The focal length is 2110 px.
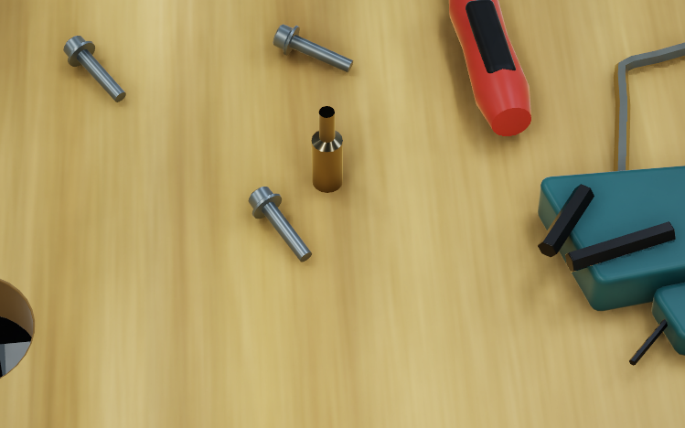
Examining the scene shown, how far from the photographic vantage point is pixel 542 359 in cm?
76.5

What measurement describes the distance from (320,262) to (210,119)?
8.5 cm

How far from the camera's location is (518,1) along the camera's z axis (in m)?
0.881

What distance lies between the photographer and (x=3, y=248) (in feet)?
2.619

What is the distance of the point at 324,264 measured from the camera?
0.793m

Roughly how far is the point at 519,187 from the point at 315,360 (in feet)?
0.373

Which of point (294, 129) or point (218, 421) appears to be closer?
point (218, 421)

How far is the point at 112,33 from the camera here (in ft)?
2.854

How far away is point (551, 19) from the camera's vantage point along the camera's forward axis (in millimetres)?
874

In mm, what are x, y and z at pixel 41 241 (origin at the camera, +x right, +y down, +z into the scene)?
(-114, 11, 800)

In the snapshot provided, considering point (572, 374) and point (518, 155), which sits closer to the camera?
point (572, 374)

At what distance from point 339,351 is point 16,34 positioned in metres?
0.209

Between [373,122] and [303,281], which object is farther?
[373,122]

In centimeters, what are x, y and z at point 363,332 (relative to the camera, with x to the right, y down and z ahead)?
(0.8, 4.3, 77.3)

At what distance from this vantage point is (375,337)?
772 mm

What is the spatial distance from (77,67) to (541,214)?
7.92 inches

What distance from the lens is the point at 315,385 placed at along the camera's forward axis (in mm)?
758
